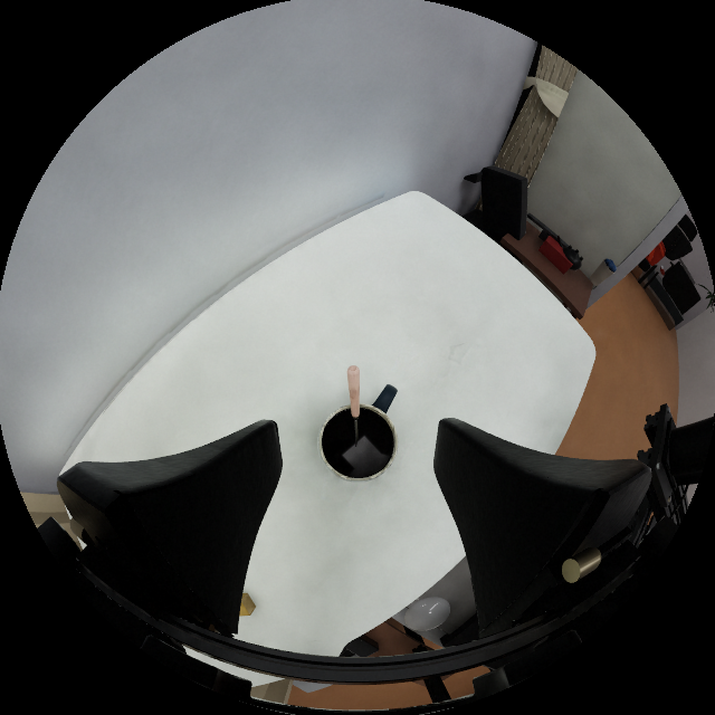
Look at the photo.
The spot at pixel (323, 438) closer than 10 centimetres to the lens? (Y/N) N
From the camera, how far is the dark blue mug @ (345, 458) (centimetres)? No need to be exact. Somewhere near 26 centimetres.
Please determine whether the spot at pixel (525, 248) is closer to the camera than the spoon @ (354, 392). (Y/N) N
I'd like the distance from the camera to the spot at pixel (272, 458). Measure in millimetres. Somewhere near 77 millimetres.
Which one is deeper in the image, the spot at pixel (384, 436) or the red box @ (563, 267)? I'd go with the red box @ (563, 267).
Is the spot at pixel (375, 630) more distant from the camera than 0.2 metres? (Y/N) Y
